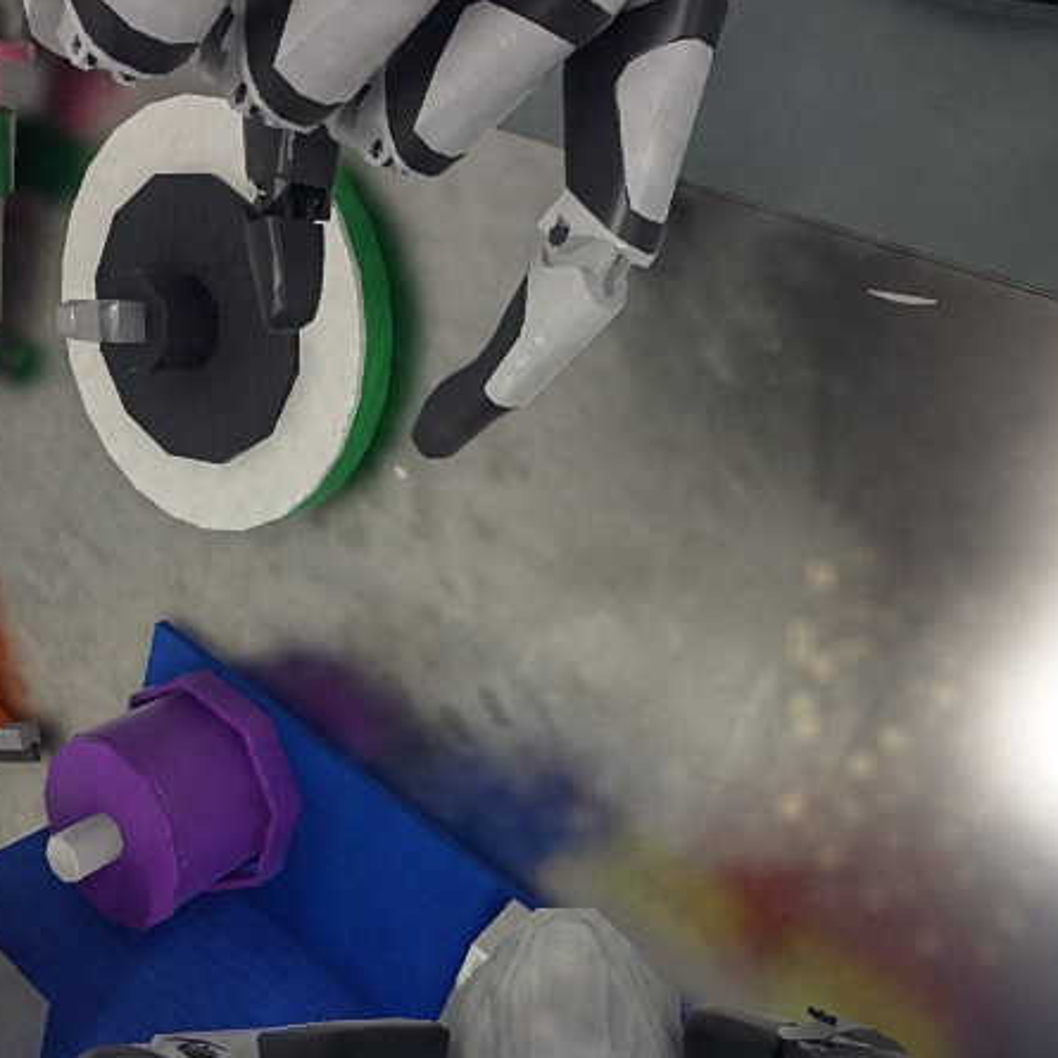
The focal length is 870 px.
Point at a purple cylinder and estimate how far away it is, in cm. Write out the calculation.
Location: (108, 795)
Endpoints: (62, 746), (156, 924)
Apparent size = sqrt((156 - 62)^2 + (924 - 746)^2) = 201 px
Real size: about 7.0 cm
Depth = focal length * real size / apparent size = 870 * 7.0 / 201 = 30.3 cm
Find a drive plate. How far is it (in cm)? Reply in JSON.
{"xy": [162, 310], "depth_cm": 26.3}
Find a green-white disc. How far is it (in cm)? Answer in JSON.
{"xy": [219, 495], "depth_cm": 30.1}
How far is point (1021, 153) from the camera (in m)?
0.811
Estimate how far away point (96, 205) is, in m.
0.303
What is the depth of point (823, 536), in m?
0.222
